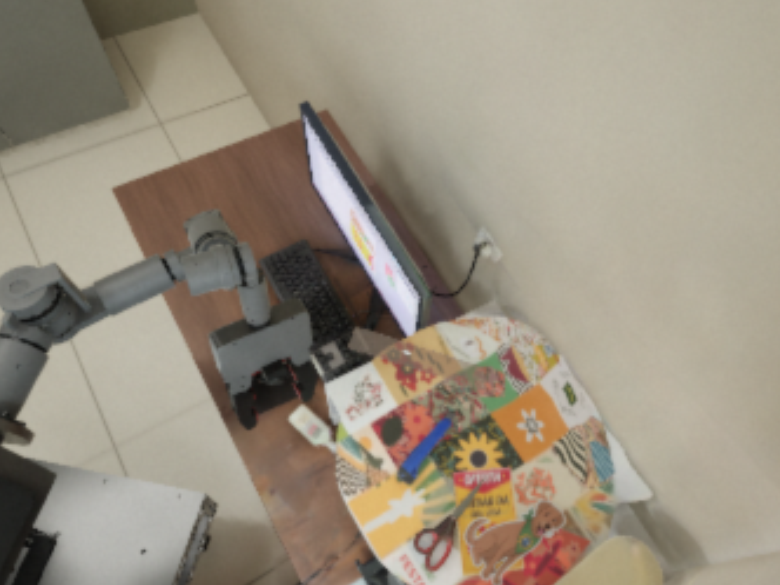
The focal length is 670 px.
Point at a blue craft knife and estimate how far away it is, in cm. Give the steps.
Location: (433, 440)
Endpoints: (408, 472), (447, 413)
Size in the image = √((447 - 408)² + (472 - 413)²) = 71 px
True size ≈ 13.6 cm
Distance = focal length · true size / size in the image = 670 · 13.6 / 71 = 128.3 cm
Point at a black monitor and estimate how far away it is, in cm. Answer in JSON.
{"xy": [323, 165], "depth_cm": 158.8}
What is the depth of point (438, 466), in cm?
130.8
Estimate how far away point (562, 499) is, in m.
1.31
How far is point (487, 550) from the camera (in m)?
1.24
